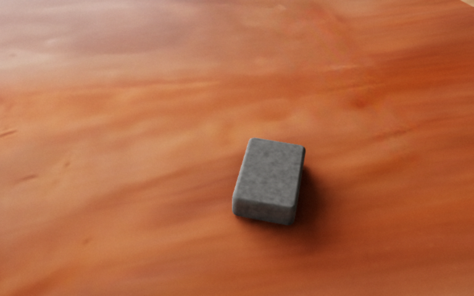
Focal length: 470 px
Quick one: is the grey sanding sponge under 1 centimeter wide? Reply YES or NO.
NO.

